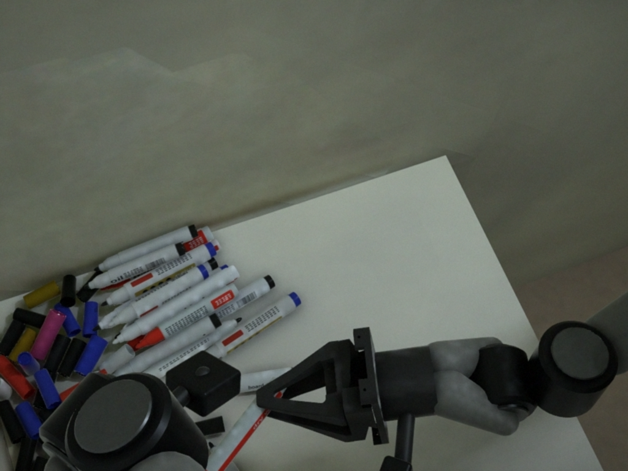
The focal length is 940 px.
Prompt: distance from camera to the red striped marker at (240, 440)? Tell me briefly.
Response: Looks like 0.759 m.

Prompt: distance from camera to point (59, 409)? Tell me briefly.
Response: Looks like 0.564 m.

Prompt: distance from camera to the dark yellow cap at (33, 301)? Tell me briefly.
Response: Looks like 0.975 m.

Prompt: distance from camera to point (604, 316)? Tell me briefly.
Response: Looks like 0.775 m.

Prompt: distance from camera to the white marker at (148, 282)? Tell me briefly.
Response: Looks like 0.973 m.

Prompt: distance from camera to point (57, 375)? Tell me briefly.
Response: Looks like 0.952 m.

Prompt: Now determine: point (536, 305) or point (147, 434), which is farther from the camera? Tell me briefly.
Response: Probably point (536, 305).

